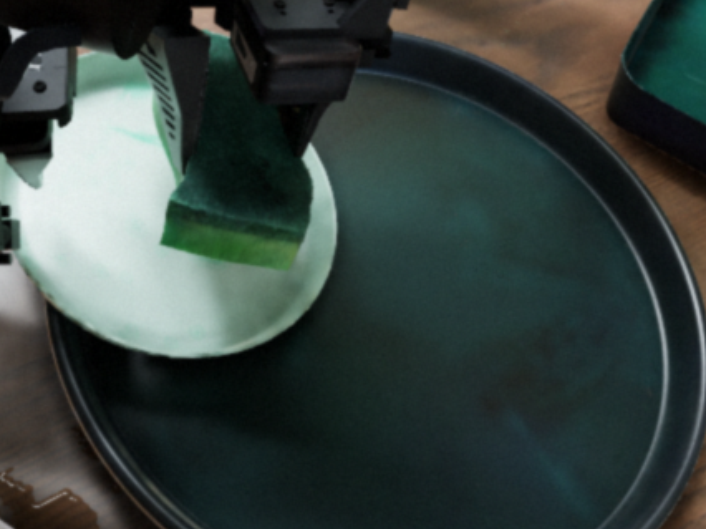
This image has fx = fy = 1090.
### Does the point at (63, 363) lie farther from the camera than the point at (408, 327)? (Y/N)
N

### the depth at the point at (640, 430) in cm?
roughly 59.8 centimetres

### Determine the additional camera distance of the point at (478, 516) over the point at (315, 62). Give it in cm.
roughly 13.7 centimetres

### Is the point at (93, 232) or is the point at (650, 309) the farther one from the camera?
the point at (650, 309)

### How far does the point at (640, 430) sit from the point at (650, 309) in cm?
roughly 7.9 centimetres

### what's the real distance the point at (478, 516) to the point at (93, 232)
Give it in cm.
roughly 24.1 centimetres

